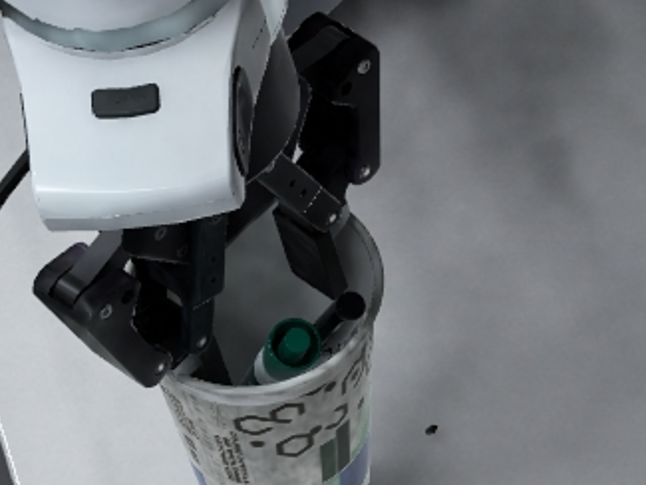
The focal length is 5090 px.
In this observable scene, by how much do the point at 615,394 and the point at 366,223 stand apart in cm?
12.8

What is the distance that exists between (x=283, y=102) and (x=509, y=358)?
295 millimetres

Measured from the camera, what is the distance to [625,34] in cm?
198.3

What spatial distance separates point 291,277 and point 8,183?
0.215 m

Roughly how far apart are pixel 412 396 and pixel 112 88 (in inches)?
14.37

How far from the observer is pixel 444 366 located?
189.3 centimetres

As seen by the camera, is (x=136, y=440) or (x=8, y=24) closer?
(x=8, y=24)

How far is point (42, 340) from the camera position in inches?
75.79

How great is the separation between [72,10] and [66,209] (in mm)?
60

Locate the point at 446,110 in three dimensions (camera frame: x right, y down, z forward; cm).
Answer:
(4.8, -5.1, 197.1)

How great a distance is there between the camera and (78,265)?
1.652 metres

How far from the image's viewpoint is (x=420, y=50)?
1.991 m

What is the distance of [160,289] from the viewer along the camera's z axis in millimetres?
1706

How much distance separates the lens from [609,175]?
6.365 ft

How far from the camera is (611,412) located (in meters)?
1.871

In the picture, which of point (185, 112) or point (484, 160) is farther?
point (484, 160)

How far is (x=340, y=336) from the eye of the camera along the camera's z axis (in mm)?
1711

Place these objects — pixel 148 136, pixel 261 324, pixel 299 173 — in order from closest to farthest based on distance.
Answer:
pixel 148 136 < pixel 299 173 < pixel 261 324

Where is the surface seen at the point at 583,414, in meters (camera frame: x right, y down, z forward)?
(0.096, 0.063, 1.872)

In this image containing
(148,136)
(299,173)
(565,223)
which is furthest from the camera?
(565,223)

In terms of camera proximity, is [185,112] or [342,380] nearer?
[185,112]

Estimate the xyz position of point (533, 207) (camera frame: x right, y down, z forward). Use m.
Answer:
(0.080, -0.013, 1.935)

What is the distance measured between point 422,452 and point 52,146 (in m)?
0.359
